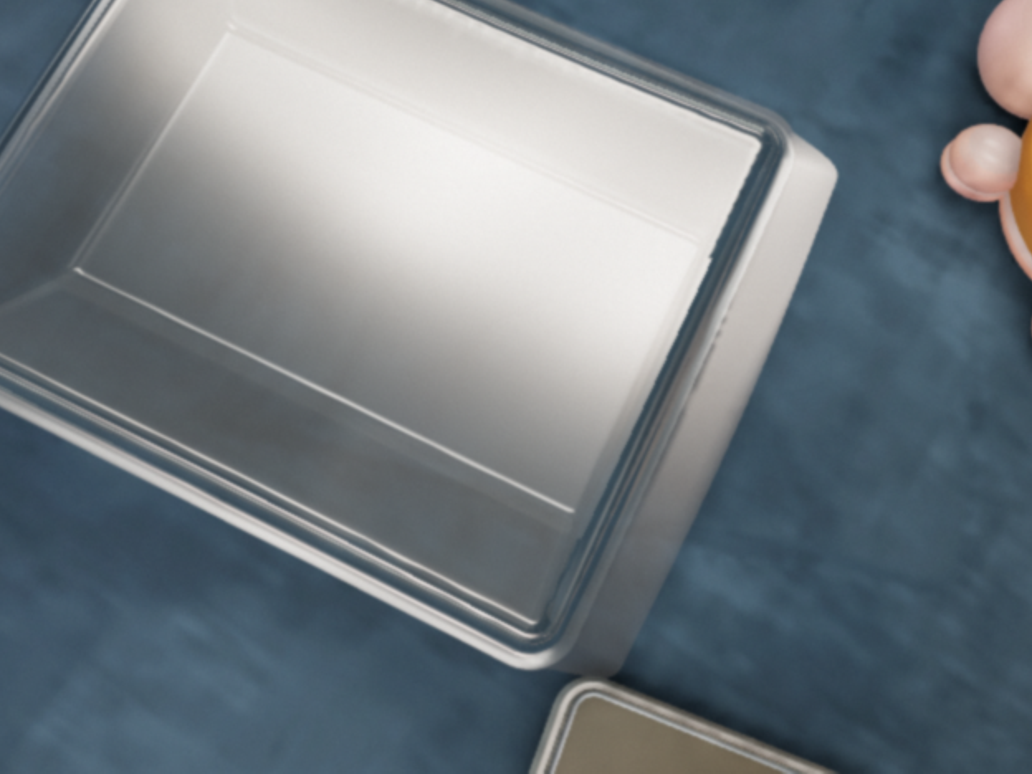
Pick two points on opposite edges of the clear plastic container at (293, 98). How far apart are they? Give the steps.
Real size ≈ 14.9 cm
Edges: (33, 84), (734, 434)
Size in pixels = √((734 − 33)² + (434 − 84)²) = 784 px
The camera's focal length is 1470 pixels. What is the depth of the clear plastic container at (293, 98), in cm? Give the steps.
Depth = focal length × real size ÷ size in pixels = 1470 × 14.9 ÷ 784 = 27.9 cm
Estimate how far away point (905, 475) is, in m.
0.30
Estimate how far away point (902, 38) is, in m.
0.33
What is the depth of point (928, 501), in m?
0.29
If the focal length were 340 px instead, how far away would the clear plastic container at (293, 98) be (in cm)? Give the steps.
Depth = focal length × real size ÷ size in pixels = 340 × 14.9 ÷ 784 = 6.5 cm
